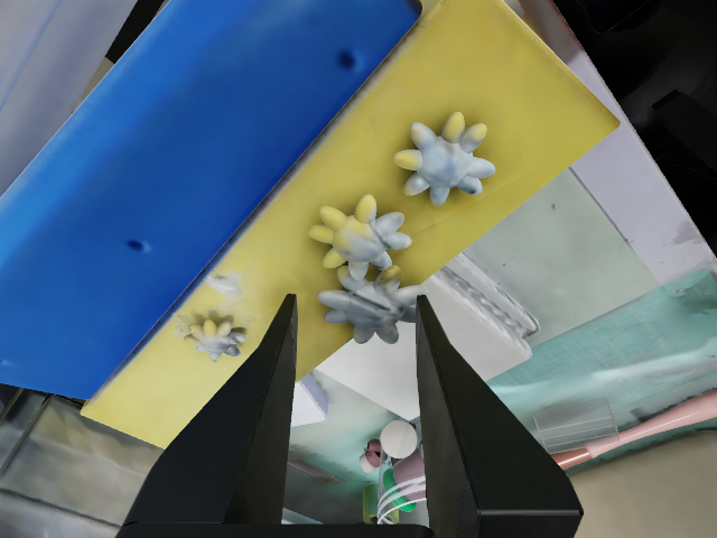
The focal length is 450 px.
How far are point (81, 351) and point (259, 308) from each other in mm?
81

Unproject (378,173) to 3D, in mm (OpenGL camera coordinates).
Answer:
(6, 28, -132)

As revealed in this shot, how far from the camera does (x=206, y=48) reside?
109 mm

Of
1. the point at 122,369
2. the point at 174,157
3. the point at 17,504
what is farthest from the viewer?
the point at 17,504

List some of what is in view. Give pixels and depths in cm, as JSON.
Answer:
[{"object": "grey flower-like ornament", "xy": [219, 341], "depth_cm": 17.3}, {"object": "small clear plastic case", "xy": [558, 430], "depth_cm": 32.7}]

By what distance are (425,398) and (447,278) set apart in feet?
0.36

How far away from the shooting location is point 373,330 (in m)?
0.17

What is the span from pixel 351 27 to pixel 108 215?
0.306 ft

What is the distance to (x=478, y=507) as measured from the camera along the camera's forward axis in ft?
0.29

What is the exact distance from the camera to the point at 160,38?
10.7cm

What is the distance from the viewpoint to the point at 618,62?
2.854 ft

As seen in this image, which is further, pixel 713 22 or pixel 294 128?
pixel 713 22

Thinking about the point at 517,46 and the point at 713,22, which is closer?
the point at 517,46

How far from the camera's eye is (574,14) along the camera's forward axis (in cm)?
81.9

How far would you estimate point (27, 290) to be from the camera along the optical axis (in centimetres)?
16.5

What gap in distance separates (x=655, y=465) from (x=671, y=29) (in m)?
0.84

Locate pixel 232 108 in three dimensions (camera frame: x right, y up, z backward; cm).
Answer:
(-3.3, 4.2, -11.8)

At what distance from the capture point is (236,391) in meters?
0.11
